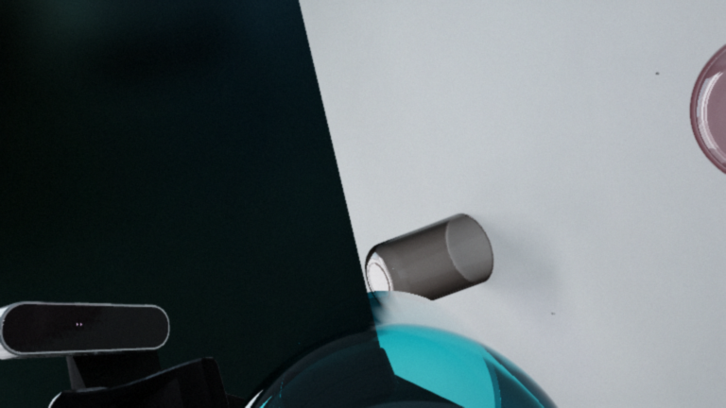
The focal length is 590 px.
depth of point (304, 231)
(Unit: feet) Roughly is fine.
6
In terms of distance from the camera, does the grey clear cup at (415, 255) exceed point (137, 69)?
Nope.
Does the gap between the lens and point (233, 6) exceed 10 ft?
Nope.
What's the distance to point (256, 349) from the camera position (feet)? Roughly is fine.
6
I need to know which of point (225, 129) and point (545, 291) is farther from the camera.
point (225, 129)
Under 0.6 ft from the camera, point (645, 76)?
Nope.
